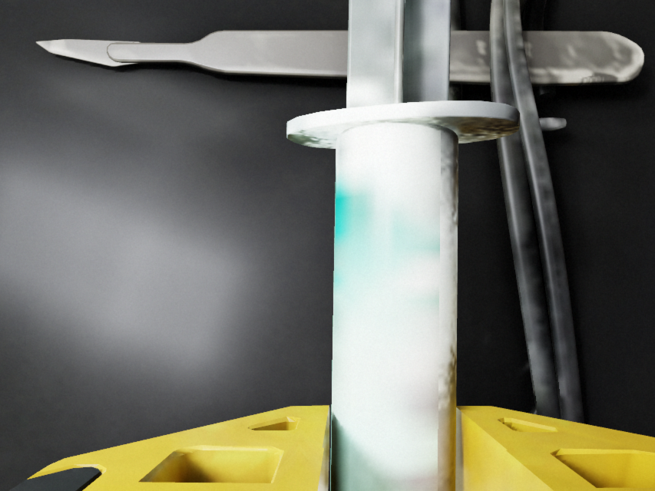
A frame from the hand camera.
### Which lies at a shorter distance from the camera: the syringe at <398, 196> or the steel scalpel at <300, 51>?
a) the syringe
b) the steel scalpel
a

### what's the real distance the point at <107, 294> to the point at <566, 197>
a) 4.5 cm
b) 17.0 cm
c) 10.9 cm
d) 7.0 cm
c

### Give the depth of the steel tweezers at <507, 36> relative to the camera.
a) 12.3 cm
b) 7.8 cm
a

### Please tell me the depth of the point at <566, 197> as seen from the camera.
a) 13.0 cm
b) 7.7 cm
a

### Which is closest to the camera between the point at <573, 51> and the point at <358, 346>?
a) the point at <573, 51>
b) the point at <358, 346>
b

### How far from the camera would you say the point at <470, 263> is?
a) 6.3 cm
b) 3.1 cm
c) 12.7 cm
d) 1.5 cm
c

